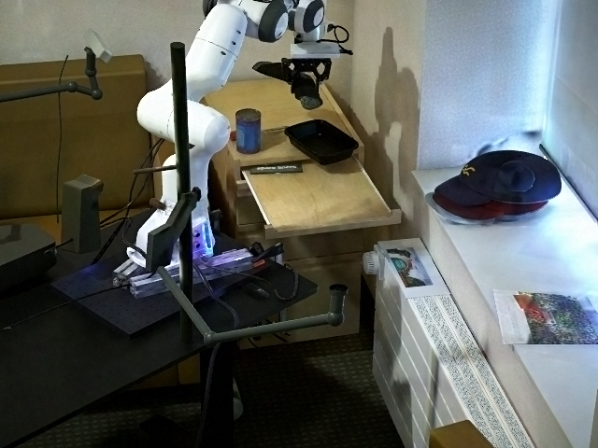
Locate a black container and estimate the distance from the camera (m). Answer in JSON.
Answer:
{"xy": [327, 136], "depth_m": 4.343}

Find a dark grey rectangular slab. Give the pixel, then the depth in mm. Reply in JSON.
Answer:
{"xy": [297, 169], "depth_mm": 4244}

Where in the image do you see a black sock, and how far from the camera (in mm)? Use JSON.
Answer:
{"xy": [301, 83], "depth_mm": 4153}

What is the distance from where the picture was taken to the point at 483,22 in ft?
12.80

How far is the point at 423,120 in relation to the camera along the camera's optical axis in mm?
4011

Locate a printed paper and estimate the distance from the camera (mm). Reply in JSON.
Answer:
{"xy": [552, 319], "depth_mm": 3415}

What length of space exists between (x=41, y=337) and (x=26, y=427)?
0.34 metres

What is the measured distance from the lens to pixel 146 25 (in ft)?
14.92

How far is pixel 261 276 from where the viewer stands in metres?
3.65

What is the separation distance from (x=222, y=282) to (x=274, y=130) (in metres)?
0.90

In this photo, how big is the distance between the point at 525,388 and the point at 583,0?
1.05m

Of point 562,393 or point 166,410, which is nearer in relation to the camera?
point 562,393

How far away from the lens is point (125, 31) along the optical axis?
4.54 metres

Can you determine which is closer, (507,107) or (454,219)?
(454,219)

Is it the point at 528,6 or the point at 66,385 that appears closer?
the point at 66,385

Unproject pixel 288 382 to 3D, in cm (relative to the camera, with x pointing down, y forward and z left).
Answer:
(49.3, 452.7, 3.3)

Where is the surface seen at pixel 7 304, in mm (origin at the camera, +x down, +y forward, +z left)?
(196, 3519, 706)

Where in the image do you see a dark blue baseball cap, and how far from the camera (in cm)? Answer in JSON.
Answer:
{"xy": [515, 167], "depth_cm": 376.0}

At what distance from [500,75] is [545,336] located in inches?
36.31

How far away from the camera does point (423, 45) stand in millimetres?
3901

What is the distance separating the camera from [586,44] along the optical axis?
3.73 meters

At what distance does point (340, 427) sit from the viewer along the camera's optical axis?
4.33m

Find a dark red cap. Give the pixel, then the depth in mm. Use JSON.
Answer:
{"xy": [501, 209], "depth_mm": 3805}
